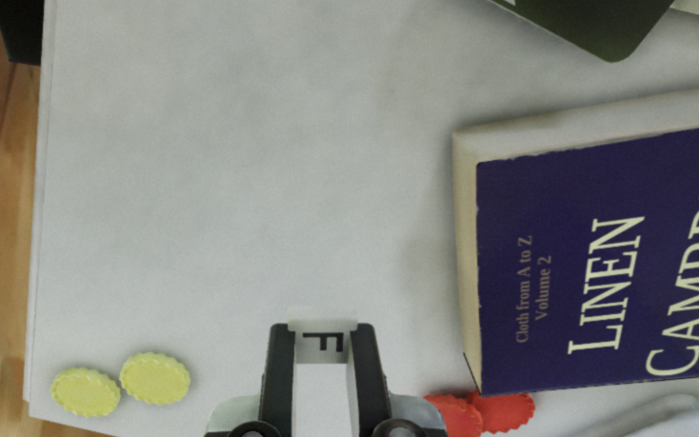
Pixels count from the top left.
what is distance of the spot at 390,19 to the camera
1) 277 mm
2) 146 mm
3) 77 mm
2
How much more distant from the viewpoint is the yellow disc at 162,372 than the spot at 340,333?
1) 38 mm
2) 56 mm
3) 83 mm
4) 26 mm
3
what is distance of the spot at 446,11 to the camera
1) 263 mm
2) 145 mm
2
